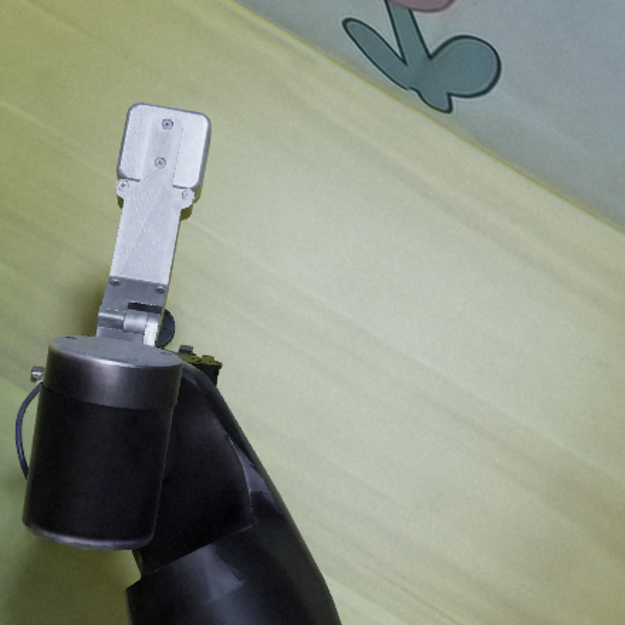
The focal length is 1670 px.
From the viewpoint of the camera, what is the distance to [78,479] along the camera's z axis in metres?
0.69

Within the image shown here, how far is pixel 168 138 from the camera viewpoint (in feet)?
2.66

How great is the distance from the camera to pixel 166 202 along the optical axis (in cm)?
80.2

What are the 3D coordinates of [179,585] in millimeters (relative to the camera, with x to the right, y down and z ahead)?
(-54, 112, 681)

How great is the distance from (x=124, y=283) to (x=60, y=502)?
0.433 ft

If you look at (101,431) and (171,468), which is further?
(171,468)

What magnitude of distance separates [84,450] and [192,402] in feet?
0.22

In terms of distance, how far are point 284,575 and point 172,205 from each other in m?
0.20

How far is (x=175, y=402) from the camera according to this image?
71.3cm

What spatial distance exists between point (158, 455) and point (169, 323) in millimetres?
311

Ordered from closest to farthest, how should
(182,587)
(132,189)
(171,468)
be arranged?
(182,587) < (171,468) < (132,189)

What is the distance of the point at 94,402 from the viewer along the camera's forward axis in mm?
688

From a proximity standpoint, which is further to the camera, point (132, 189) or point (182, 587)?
point (132, 189)

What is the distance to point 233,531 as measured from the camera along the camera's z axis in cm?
71.9

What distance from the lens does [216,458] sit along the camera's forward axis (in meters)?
0.74

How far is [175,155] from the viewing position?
80.8cm

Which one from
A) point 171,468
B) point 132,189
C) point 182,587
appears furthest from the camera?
point 132,189

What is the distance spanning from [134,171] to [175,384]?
14.4 cm

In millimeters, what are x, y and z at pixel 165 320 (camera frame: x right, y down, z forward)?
(-89, 5, 1013)

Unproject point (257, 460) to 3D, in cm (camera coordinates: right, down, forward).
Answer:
(-2.4, 6.6, 74.3)

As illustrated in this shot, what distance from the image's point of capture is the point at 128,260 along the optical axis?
0.79 m
